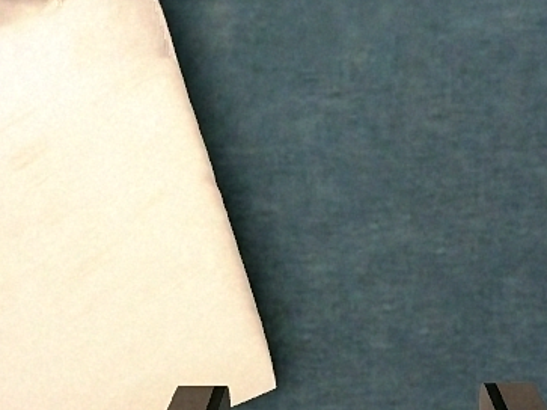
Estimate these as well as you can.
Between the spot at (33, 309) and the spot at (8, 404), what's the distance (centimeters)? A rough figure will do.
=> About 5cm
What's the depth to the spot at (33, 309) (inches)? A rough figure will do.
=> About 19in
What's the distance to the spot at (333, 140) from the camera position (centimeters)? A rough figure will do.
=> About 48cm
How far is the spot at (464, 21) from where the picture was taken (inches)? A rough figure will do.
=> About 19in
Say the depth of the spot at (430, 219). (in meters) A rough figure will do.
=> About 0.49m
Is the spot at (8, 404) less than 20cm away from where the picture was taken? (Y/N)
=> N
